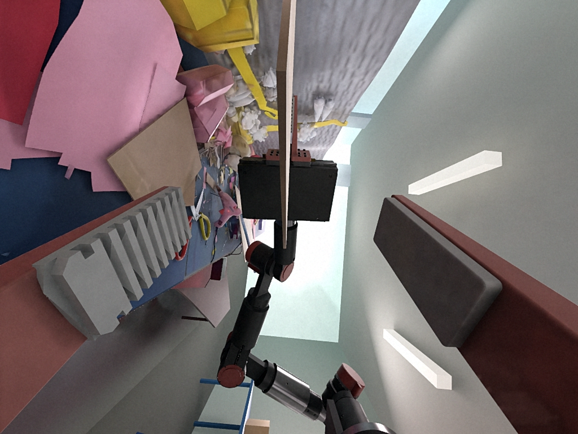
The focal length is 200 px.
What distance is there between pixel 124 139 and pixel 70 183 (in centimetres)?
8.4

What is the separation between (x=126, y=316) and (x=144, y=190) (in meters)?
1.65

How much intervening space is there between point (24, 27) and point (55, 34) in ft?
0.11

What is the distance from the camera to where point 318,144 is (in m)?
1.07

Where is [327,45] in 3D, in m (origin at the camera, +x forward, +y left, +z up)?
(0.477, -0.092, 0.414)

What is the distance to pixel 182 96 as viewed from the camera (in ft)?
1.19

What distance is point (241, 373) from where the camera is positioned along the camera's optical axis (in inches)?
17.47

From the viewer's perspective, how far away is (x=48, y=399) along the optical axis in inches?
38.58

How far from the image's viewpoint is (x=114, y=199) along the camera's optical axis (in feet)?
0.94

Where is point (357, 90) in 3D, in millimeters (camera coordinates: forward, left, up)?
(645, -223, 413)

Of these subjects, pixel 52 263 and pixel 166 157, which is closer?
pixel 52 263

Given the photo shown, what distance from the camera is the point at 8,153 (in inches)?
6.85

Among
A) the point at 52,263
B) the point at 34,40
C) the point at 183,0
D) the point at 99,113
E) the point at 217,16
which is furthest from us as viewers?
the point at 217,16

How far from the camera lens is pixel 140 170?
306mm

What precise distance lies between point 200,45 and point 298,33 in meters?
0.22

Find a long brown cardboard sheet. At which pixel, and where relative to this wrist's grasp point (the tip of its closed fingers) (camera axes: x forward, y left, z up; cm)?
[282,78], offset (-2.2, -0.1, 3.5)

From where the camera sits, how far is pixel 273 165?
273 millimetres

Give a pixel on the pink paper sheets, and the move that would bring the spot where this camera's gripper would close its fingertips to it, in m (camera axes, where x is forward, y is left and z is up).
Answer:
[75,101], offset (0.133, 0.220, 0.120)

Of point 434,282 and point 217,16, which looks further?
point 217,16
